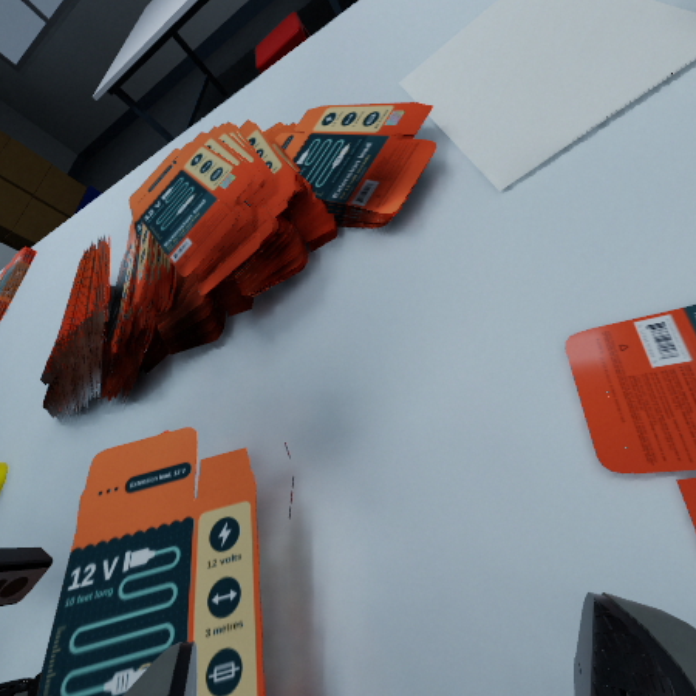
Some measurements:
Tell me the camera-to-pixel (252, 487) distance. About 282 millimetres.
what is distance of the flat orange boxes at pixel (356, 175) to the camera The depth is 408 millimetres.
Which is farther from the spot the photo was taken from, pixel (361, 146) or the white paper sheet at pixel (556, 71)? I think pixel (361, 146).
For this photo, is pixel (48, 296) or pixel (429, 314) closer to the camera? I'd say pixel (429, 314).
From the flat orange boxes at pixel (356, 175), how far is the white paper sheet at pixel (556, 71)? roughly 231 millimetres
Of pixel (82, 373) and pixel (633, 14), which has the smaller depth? Looks like pixel (633, 14).
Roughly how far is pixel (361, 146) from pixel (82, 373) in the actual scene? It's about 548 millimetres.
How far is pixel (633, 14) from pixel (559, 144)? 162 millimetres
